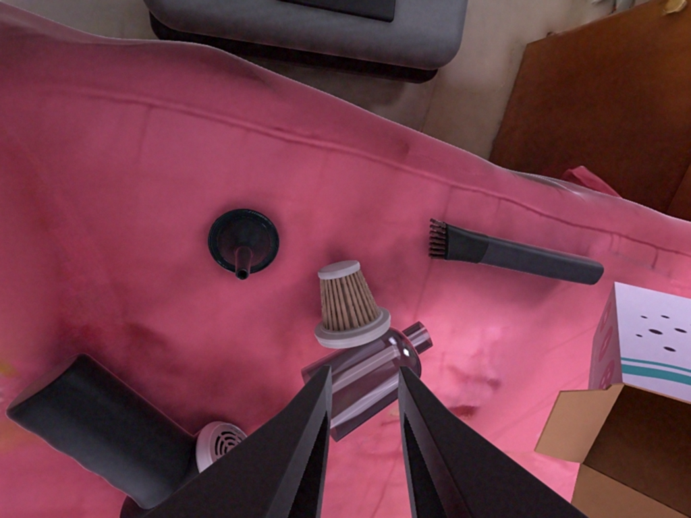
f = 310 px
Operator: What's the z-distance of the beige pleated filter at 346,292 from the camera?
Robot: 0.185 metres
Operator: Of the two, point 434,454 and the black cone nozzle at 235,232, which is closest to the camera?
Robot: point 434,454
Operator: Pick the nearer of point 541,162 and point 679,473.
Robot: point 679,473
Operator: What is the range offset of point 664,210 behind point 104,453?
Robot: 0.280 metres
